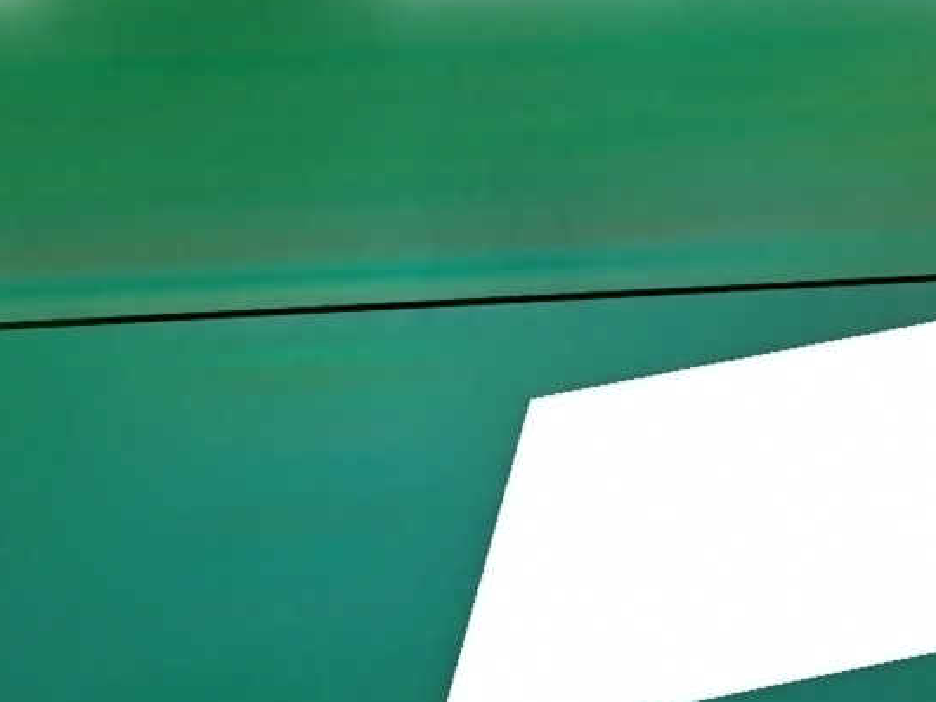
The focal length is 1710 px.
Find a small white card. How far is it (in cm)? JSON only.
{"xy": [775, 579], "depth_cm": 16.9}
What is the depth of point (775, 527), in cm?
17.0
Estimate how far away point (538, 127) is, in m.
0.181
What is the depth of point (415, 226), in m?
0.178
